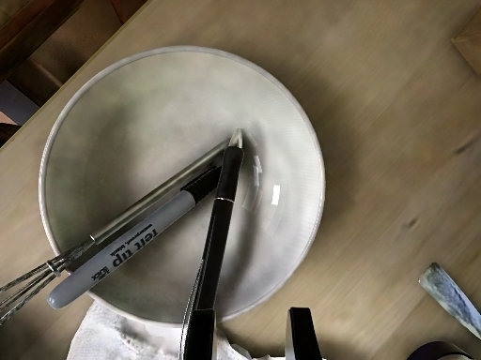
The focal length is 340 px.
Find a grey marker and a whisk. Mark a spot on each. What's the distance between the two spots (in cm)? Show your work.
Grey marker: at (124, 251), depth ≈ 16.7 cm
Whisk: at (127, 217), depth ≈ 17.2 cm
Offset across the image ≈ 1.6 cm
Depth offset = 17.2 - 16.7 = 0.5 cm
Straight-line distance = √(offset across the image² + depth offset²) = √(1.6² + 0.5²) = 1.7 cm
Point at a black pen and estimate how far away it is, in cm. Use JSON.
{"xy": [221, 230], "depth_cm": 18.3}
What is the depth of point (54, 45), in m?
0.997
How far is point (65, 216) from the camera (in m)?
0.170
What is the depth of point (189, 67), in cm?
17.7
